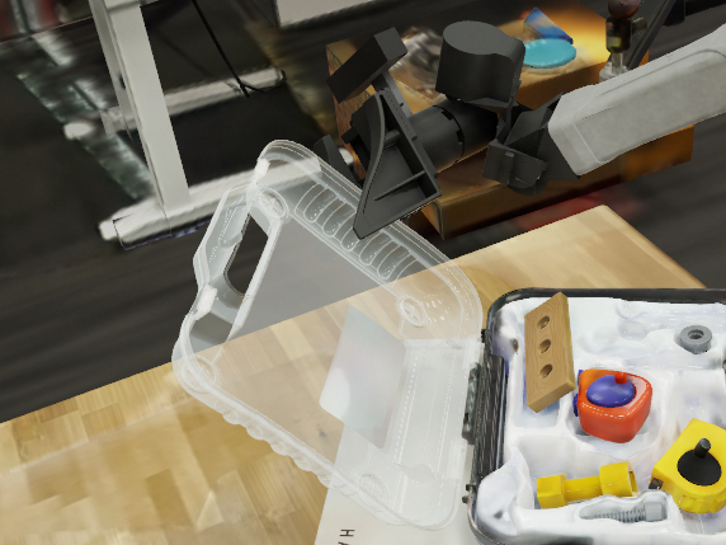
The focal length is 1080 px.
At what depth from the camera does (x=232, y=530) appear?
38.61 inches

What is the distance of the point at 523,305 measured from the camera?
3.109 ft

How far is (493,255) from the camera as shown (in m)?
1.263

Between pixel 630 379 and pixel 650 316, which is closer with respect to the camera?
pixel 630 379

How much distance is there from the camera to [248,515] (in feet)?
3.258

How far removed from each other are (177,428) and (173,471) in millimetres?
59

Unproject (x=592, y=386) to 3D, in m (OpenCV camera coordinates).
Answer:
(0.171, 0.086, 0.820)

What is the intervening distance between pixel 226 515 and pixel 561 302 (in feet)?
1.191

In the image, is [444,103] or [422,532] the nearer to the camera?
[422,532]

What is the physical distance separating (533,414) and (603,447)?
0.065m

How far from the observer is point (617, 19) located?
1042mm

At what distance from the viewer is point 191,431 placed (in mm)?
1090

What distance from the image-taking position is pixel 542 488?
78.5cm

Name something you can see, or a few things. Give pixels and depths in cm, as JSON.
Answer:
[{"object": "brown wooden block", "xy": [552, 357], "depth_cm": 86.4}, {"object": "grey toy screw", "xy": [649, 512], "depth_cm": 73.2}, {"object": "yellow toy", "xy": [711, 455], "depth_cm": 77.4}]

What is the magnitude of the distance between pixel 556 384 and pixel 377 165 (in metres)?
0.224

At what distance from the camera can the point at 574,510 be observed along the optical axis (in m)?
0.745

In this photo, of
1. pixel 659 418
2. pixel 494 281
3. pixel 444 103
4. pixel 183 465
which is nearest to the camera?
pixel 659 418

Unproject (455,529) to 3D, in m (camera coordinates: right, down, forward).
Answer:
(0.069, 0.192, 0.815)
